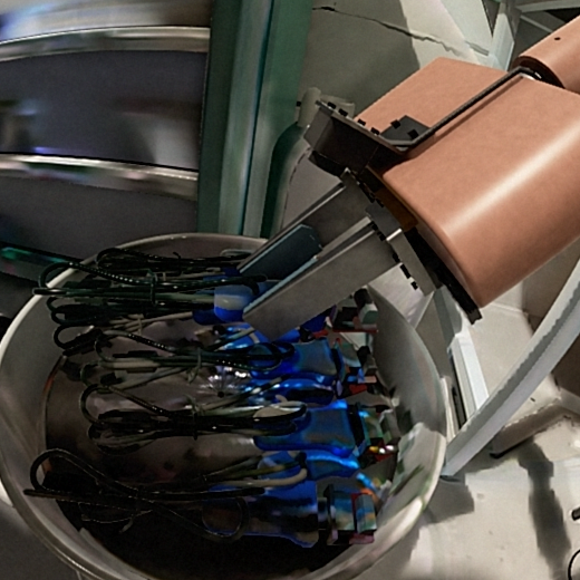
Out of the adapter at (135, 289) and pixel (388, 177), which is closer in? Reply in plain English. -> Pixel (388, 177) is in front.
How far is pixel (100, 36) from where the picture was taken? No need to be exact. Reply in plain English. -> Depth: 28 centimetres.
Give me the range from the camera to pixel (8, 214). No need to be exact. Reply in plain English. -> The camera is 44 centimetres from pixel (8, 214).
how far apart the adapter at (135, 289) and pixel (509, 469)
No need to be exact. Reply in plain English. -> They're about 68 centimetres apart.
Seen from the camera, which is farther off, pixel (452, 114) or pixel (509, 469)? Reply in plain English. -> Pixel (509, 469) is the more distant one.
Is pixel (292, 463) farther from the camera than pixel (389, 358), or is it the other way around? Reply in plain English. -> My answer is pixel (389, 358).
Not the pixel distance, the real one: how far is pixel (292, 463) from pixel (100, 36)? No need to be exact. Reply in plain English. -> Roughly 41 centimetres in a straight line.
